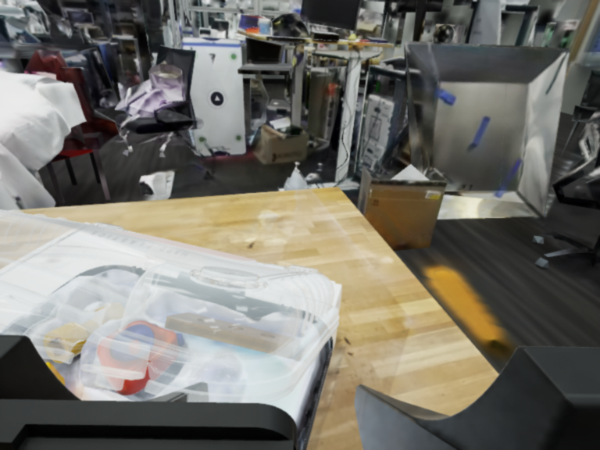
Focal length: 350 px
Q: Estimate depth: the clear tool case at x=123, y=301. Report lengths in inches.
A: 7 inches
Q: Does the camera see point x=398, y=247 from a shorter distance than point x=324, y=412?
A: nope
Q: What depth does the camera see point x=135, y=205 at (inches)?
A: 33 inches
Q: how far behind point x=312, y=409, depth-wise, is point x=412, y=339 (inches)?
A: 10 inches
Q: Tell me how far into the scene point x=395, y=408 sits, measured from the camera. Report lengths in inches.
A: 4 inches
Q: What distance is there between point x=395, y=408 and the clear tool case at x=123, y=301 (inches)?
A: 5 inches
